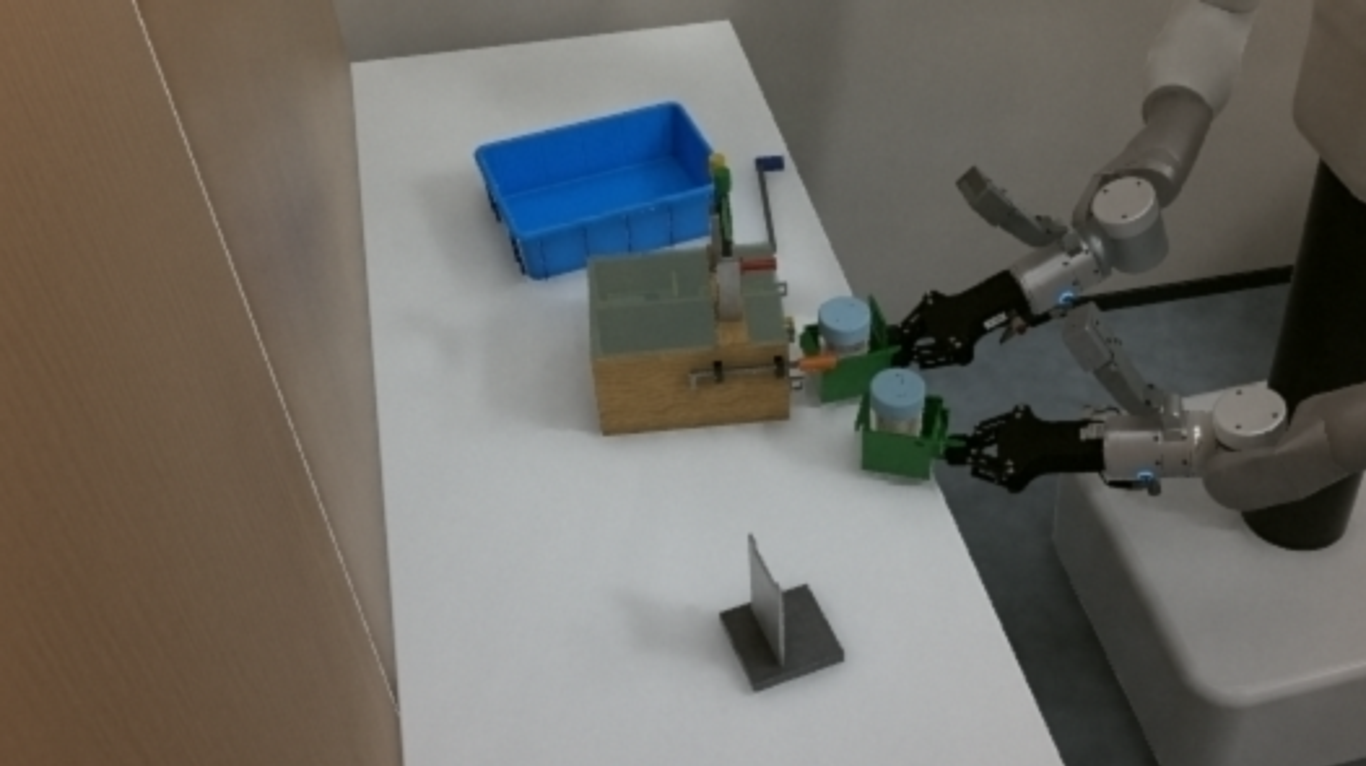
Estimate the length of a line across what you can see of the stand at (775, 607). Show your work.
Real size ≈ 8.2 cm
Opposite edges: (725, 633), (809, 590)
Size in the image = sqrt((809 - 725)^2 + (633 - 590)^2) = 94 px
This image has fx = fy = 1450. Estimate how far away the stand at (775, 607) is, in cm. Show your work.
Distance from the camera = focal length * real size / size in the image = 1450 * 8.2 / 94 = 126.5 cm
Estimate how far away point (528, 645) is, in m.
1.203
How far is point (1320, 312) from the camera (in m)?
1.500
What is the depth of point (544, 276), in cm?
152.9
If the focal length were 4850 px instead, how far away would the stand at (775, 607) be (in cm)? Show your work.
Distance from the camera = focal length * real size / size in the image = 4850 * 8.2 / 94 = 423.1 cm
